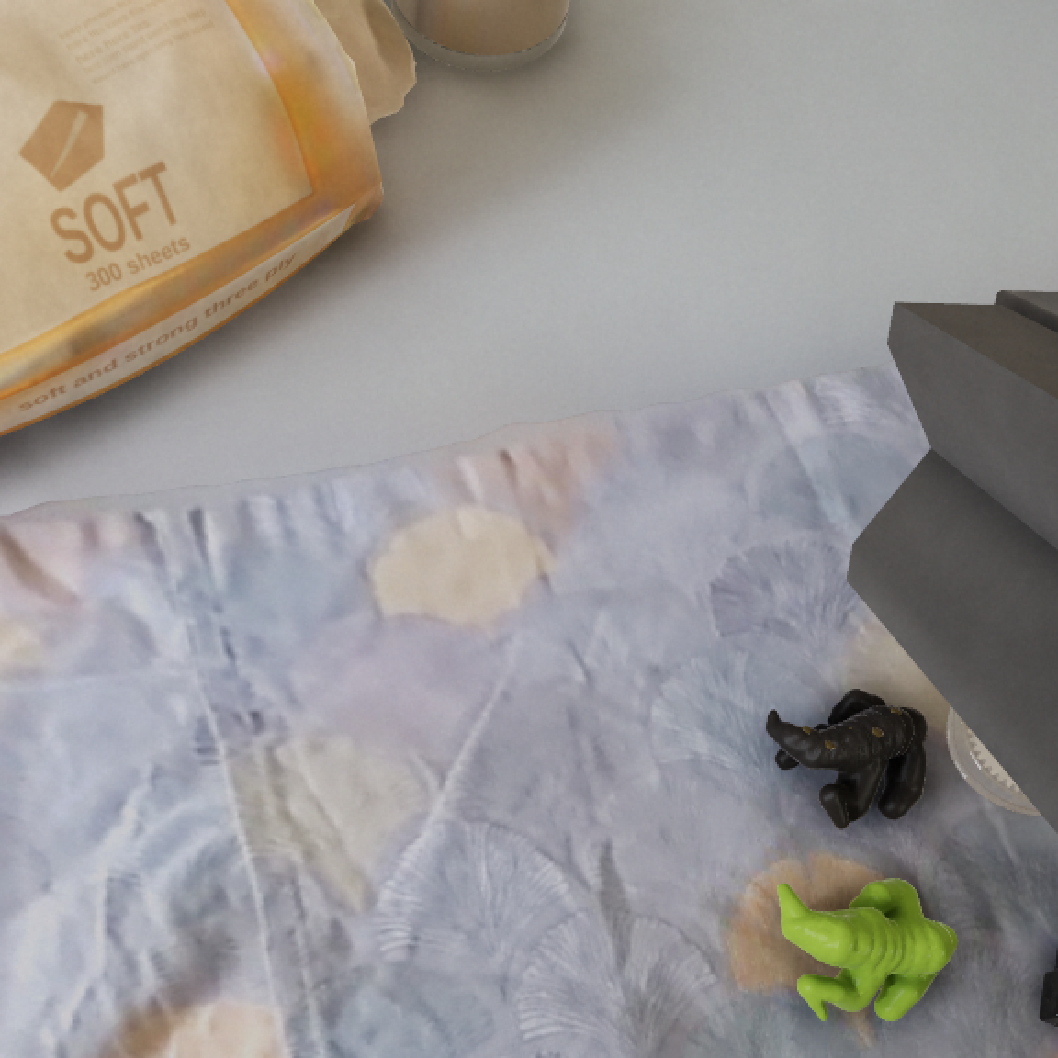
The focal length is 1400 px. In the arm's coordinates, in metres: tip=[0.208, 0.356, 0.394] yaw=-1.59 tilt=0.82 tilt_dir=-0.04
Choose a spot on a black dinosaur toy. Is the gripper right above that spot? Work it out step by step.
Black dinosaur toy: at (873, 742)
Going straight down, the gripper lands at: (299, 962)
Error right in the picture ~ 0.164 m
Error up in the picture ~ 0.061 m
Picture right, in the arm's axes = (cos(yaw), sin(yaw)) = (cos(-1.59), sin(-1.59)) = (-0.019, -1.000)
Picture up, in the arm's axes = (-sin(yaw), cos(yaw)) = (1.000, -0.019)
Move = error right * picture right + error up * picture up = 0.164 * (-0.019, -1.000) + 0.061 * (1.000, -0.019) = (0.058, -0.165) m
New position = tip + move = (0.208, 0.356) + (0.058, -0.165) = (0.266, 0.191) m
Distance to move = sqrt(0.058**2 + (-0.165)**2) = 0.175 m
Lined up (within 0.02 m)? 0.175 >= 0.02, so no
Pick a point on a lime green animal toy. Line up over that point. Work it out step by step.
Lime green animal toy: at (911, 956)
Going straight down, the gripper lands at: (299, 962)
Error right in the picture ~ 0.166 m
Error up in the picture ~ 0.001 m
Picture right, in the arm's axes = (cos(yaw), sin(yaw)) = (cos(-1.59), sin(-1.59)) = (-0.019, -1.000)
Picture up, in the arm's axes = (-sin(yaw), cos(yaw)) = (1.000, -0.019)
Move = error right * picture right + error up * picture up = 0.166 * (-0.019, -1.000) + 0.001 * (1.000, -0.019) = (-0.002, -0.166) m
New position = tip + move = (0.208, 0.356) + (-0.002, -0.166) = (0.206, 0.190) m
Distance to move = sqrt((-0.002)**2 + (-0.166)**2) = 0.166 m
Lined up before moving (within 0.02 m)? 0.166 >= 0.02, so no
